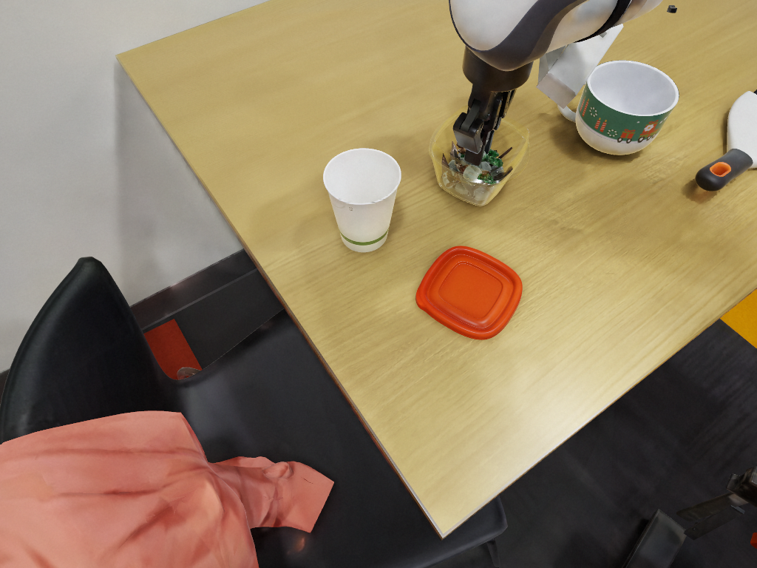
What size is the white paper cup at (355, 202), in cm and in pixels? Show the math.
Actual size ≈ 12.3 cm
Opposite edges: (345, 245), (368, 148)
Size in pixels = sqrt((368 - 345)^2 + (245 - 148)^2) = 100 px
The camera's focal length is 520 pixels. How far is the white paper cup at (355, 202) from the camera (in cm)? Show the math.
Depth = focal length * actual size / size in pixels = 520 * 12.3 / 100 = 64.0 cm
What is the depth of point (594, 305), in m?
0.621
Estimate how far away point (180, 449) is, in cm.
54.5
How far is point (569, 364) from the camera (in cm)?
58.1
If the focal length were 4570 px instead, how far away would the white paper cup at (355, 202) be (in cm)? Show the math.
Depth = focal length * actual size / size in pixels = 4570 * 12.3 / 100 = 562.1 cm
